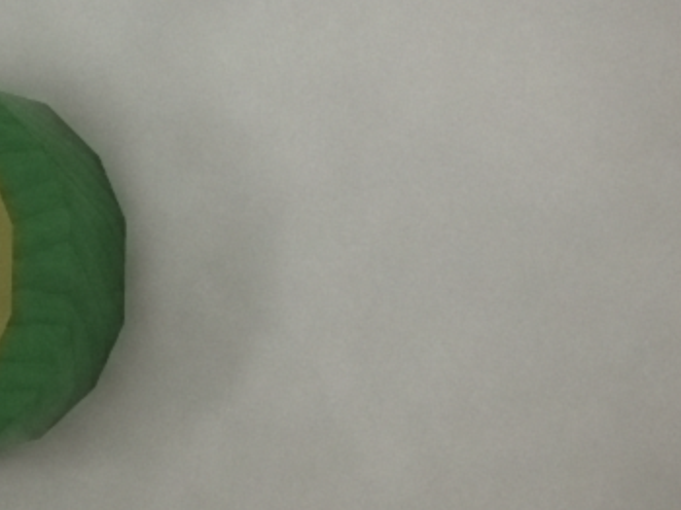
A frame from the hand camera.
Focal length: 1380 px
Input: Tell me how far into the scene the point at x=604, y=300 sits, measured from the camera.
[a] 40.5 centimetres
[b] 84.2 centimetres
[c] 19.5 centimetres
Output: c
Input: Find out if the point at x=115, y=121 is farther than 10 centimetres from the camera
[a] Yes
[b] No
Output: a
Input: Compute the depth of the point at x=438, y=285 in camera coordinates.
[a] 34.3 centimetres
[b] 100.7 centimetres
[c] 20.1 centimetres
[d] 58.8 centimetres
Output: c
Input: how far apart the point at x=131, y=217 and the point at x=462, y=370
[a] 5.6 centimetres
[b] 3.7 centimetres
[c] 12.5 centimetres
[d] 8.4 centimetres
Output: a
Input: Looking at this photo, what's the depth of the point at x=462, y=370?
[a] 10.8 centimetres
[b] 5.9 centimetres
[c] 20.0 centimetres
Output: c
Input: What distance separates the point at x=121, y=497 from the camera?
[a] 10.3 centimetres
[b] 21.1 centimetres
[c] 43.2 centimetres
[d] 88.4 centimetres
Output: b
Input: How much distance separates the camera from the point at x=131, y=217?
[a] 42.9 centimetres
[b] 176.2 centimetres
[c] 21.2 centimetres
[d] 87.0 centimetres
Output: c
